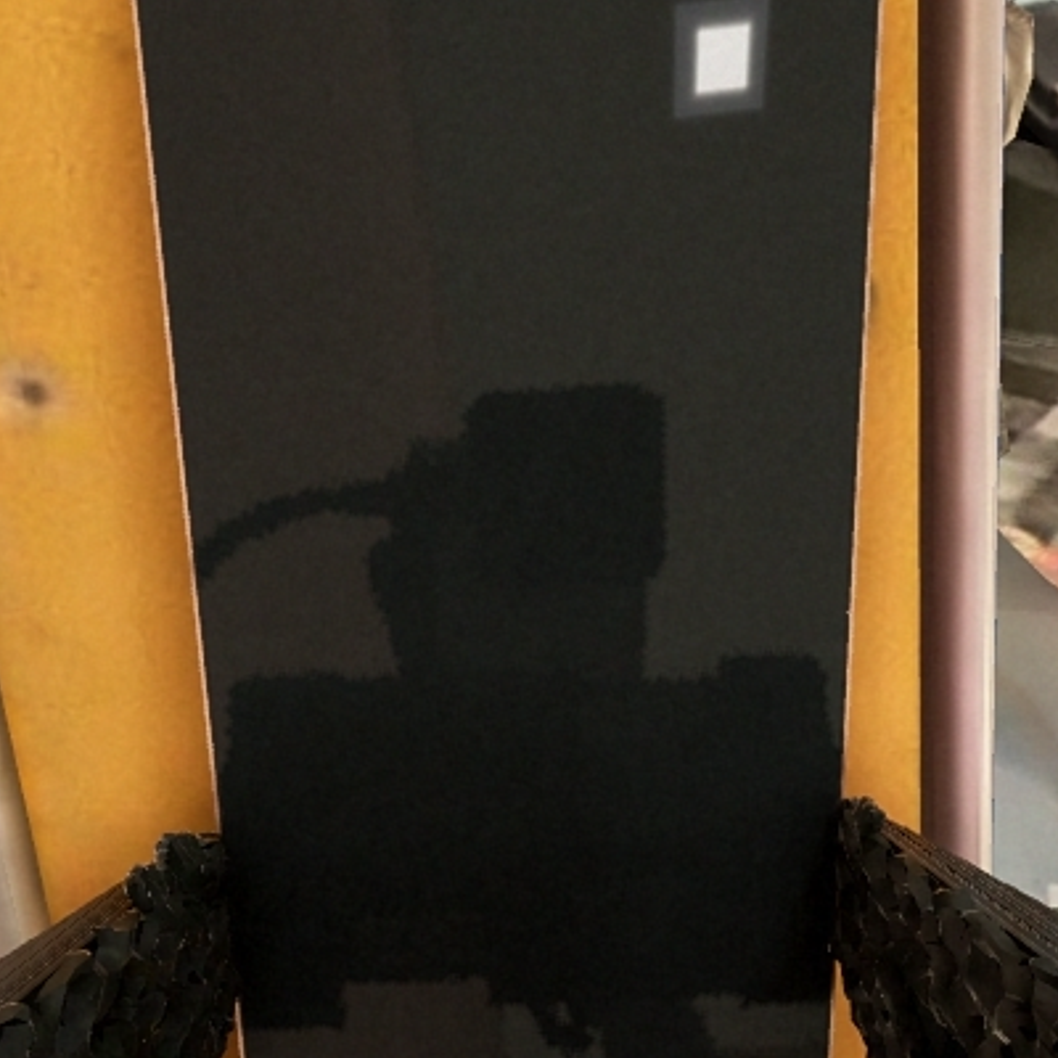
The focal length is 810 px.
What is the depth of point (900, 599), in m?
0.099
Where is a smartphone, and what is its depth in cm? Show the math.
Position in the image: (485, 831)
Opposite edges: (193, 596), (853, 596)
Apparent size = 853 - 193 = 660 px
True size: about 7.2 cm
Depth = focal length * true size / apparent size = 810 * 7.2 / 660 = 8.8 cm
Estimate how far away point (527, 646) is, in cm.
9.0
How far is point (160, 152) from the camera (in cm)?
8.0
